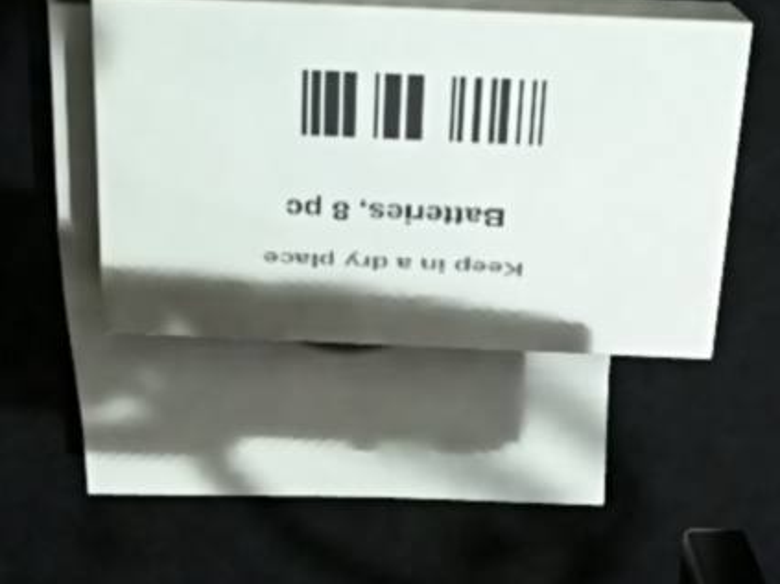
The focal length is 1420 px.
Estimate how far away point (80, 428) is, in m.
0.238
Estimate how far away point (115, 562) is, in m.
0.247
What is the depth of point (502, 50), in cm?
18.8
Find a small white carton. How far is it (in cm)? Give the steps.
Location: (214, 116)
Opposite edges: (96, 153), (733, 181)
Size in the image = sqrt((733 - 96)**2 + (181 - 153)**2) = 638 px
Real size ~ 8.7 cm
Depth = focal length * real size / size in the image = 1420 * 8.7 / 638 = 19.4 cm
